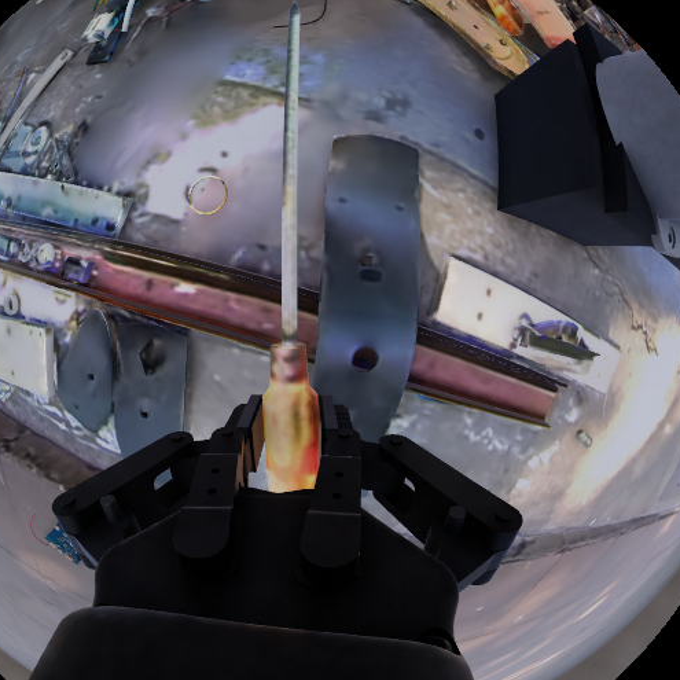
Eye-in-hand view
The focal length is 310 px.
closest to cam between the yellow orange handled screwdriver located at (290, 375) and the long off-white plate located at (28, 342)?
1: the yellow orange handled screwdriver
2: the long off-white plate
1
Could you work out the distance between the white plate located at (514, 326) and the reddish metal rail located at (182, 300)?
1: 31 cm
2: 17 cm
3: 10 cm
1
Along the viewing direction, how far away is the curved metal strap located at (366, 201)?
1: 85 cm
2: 45 cm
3: 160 cm
4: 24 cm
4
